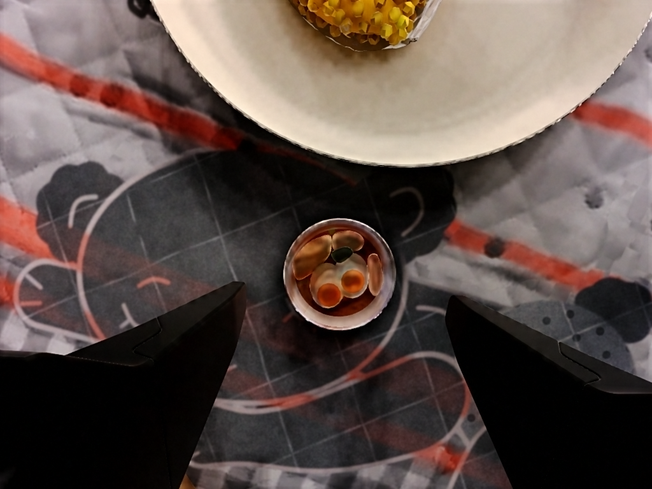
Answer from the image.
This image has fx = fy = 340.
### I want the depth gap: how far behind the spot at pixel column 188, row 389 is the spot at pixel column 62, row 341 (centimeters)? Reply in plain English.
My estimate is 7.4 centimetres.

### I want the depth gap: how far behind the spot at pixel column 230, row 346 is the spot at pixel column 582, row 308 (centimeters)? Reply in plain English.
My estimate is 5.5 centimetres.

### Measure the spot at pixel column 104, row 49 to the spot at pixel column 582, row 308, straight line. I need it in centimeters. Reply in plain English.
Around 24.0 centimetres, point to point.

### what's the real distance the spot at pixel column 402, row 470 to the spot at pixel column 230, row 346
I need it in centimeters. Reply in plain English.
My estimate is 10.9 centimetres.

### Give me the depth of the spot at pixel column 50, row 29. I need it in centimeters. Reply in plain English.
It's about 14.6 centimetres away.

### Guess how far the spot at pixel column 104, row 49 is from the lens. I need it in centimeters. Reply in plain English.
Approximately 14.6 centimetres.

### I'd like the distance from the camera to the spot at pixel column 402, row 470. I need it in centimeters. Reply in plain English.
15.0 centimetres or so.

